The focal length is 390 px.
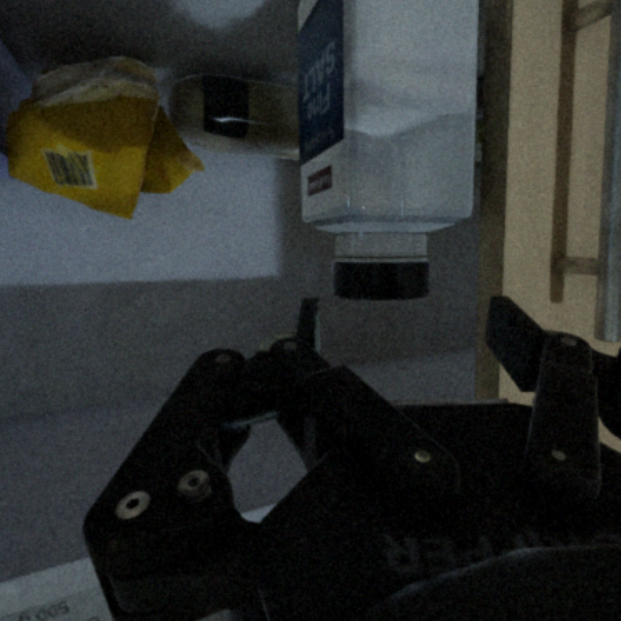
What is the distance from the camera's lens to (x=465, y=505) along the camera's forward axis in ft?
0.22

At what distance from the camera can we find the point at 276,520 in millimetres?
69

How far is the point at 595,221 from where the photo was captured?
218 mm

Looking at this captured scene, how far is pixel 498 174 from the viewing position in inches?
7.63

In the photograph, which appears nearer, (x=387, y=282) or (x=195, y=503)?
(x=195, y=503)

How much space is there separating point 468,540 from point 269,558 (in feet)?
0.10

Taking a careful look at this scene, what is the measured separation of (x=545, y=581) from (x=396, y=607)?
0.01 meters

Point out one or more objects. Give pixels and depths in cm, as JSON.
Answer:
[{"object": "yellow bag", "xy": [108, 126], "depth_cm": 23.5}, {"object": "plastic bottle", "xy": [387, 189], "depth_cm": 17.4}]

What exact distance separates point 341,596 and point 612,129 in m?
0.22

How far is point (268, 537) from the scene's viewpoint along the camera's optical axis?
0.220 feet

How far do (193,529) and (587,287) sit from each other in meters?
0.25

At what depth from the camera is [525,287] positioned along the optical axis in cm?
20.4

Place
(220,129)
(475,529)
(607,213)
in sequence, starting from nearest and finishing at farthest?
(475,529)
(607,213)
(220,129)

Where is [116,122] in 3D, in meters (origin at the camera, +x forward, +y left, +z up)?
(0.232, 0.112, 0.110)

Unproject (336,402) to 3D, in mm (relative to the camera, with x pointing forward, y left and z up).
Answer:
(85, -6, -20)

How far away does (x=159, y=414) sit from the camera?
0.302 ft

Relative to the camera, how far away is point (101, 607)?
0.29 metres

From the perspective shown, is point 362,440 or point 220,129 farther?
point 220,129
